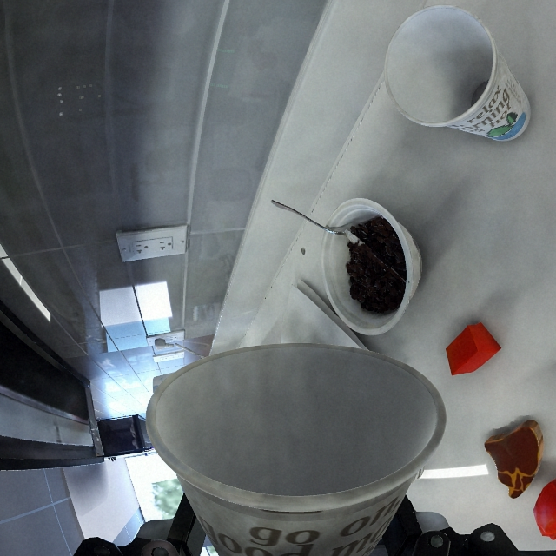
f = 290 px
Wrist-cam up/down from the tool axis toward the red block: up
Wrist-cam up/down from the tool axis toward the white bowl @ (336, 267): up
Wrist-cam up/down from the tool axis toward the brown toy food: down
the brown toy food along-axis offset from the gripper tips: 5.8 centimetres
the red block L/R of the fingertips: right
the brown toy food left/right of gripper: right
